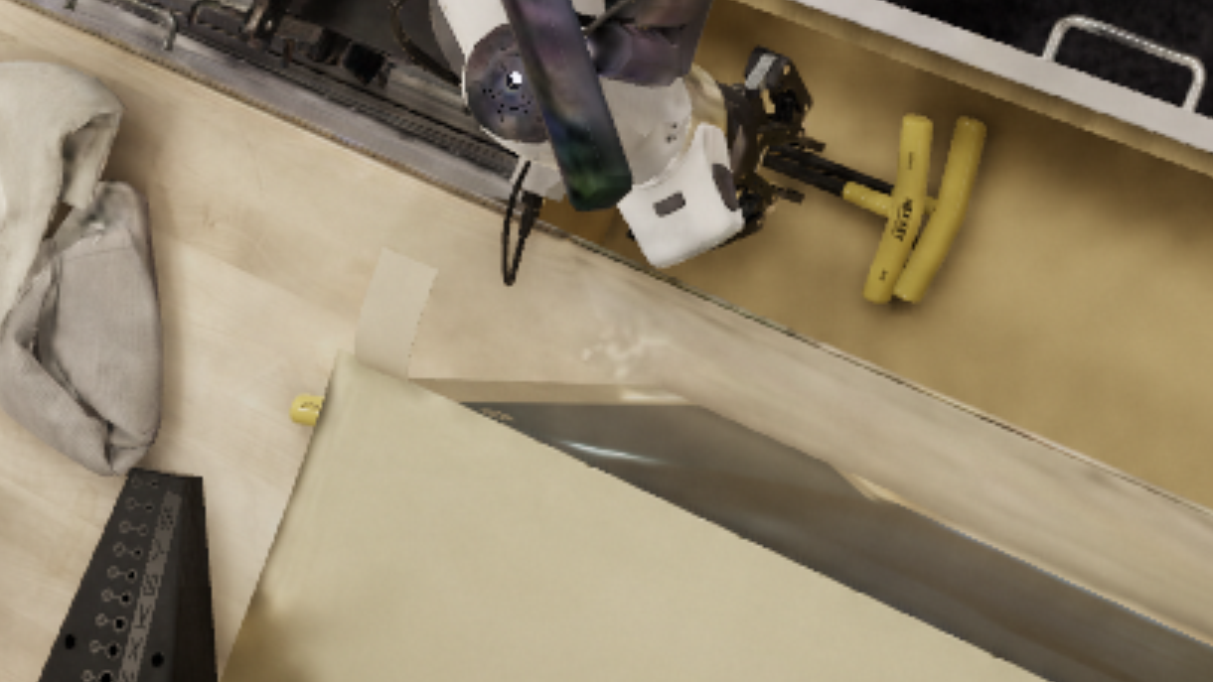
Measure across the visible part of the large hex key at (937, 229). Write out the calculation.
Physical size ~ 12.9 cm
Opposite edges: (913, 303), (974, 119)
Size in the image = sqrt((974 - 913)**2 + (303 - 119)**2) = 194 px
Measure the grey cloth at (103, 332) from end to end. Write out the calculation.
Physical size ~ 15.6 cm
Opposite edges: (38, 437), (154, 253)
Size in the image = sqrt((154 - 38)**2 + (437 - 253)**2) = 218 px
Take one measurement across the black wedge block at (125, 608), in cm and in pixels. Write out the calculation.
Physical size ~ 10.8 cm
Opposite edges: (77, 588), (214, 647)
Size in the image = sqrt((214 - 77)**2 + (647 - 588)**2) = 149 px
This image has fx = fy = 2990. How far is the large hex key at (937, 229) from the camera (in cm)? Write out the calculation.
Depth = focal length * physical size / size in the image = 2990 * 12.9 / 194 = 198.8 cm
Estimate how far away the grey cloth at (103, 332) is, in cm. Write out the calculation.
Depth = focal length * physical size / size in the image = 2990 * 15.6 / 218 = 214.0 cm
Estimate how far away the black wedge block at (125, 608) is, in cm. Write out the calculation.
Depth = focal length * physical size / size in the image = 2990 * 10.8 / 149 = 216.7 cm
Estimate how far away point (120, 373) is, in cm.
207.1
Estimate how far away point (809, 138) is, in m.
2.005
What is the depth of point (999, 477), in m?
1.797
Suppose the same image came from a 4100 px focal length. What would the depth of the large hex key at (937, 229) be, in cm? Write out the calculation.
Depth = focal length * physical size / size in the image = 4100 * 12.9 / 194 = 272.6 cm
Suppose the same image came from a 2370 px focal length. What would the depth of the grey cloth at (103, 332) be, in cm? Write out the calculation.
Depth = focal length * physical size / size in the image = 2370 * 15.6 / 218 = 169.6 cm
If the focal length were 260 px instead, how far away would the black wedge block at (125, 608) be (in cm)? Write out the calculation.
Depth = focal length * physical size / size in the image = 260 * 10.8 / 149 = 18.8 cm
